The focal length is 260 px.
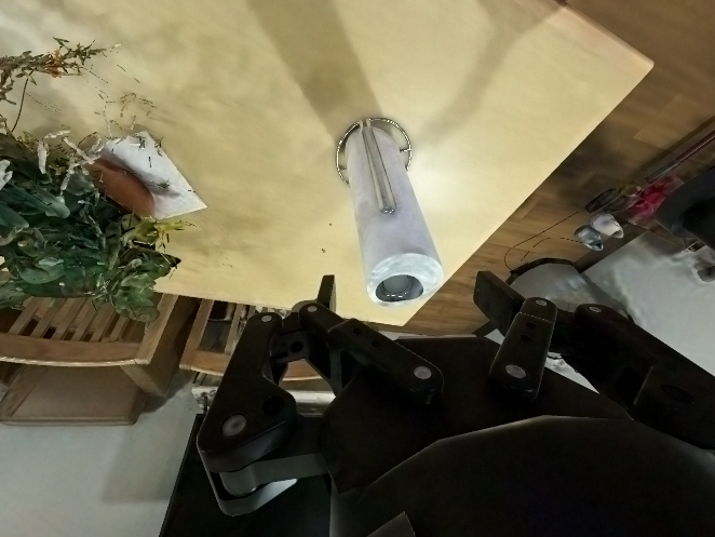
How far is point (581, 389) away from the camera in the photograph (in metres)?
0.07

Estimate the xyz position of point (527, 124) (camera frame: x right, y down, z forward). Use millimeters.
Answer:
(267, -227, 410)

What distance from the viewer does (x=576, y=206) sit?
4.838 ft

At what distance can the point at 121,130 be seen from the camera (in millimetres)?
378

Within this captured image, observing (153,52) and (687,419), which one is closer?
(687,419)

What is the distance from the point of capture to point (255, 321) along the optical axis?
105 millimetres

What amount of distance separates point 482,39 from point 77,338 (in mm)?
1161

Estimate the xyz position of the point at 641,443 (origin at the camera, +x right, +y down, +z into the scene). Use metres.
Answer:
(0.038, 0.024, 0.036)

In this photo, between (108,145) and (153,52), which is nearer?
(153,52)

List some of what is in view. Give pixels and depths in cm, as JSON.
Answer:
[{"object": "green plant", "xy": [59, 224], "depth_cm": 29.9}, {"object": "paper towel holder", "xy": [386, 210], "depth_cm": 22.7}, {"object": "white paper sheet", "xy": [180, 201], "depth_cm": 47.0}]

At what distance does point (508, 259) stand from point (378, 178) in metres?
1.81

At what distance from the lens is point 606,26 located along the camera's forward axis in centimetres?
89.3

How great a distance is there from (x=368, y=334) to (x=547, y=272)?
2057 millimetres

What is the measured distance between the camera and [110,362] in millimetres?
720

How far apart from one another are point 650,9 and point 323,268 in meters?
1.38

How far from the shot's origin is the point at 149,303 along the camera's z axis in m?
0.46

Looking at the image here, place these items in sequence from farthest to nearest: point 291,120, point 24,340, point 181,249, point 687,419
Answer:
point 24,340 → point 181,249 → point 291,120 → point 687,419

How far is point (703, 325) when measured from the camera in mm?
1265
